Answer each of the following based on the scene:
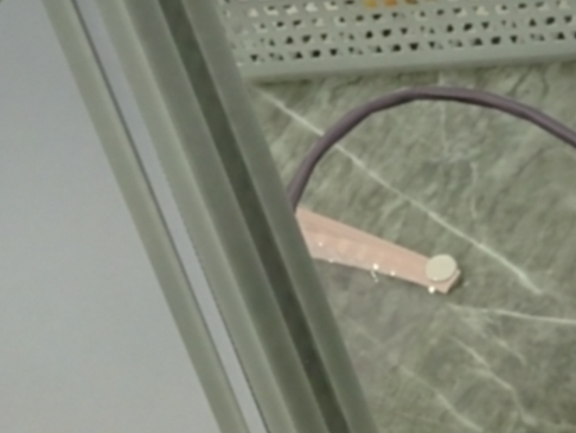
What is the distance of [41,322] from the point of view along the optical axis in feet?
3.94

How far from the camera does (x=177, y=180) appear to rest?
3.662ft

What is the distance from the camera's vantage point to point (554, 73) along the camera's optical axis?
2.33m

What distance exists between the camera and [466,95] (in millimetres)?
1821

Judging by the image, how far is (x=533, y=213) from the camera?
7.367 feet

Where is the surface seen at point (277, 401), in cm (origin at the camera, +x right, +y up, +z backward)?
(-0.3, -5.0, -116.3)

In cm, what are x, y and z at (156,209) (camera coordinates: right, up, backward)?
(-3.4, 0.2, -113.2)

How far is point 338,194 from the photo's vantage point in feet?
7.56

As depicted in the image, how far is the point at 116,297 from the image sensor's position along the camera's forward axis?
1173 mm

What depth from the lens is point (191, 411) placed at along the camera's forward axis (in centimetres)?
119.2

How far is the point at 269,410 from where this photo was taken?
1168mm
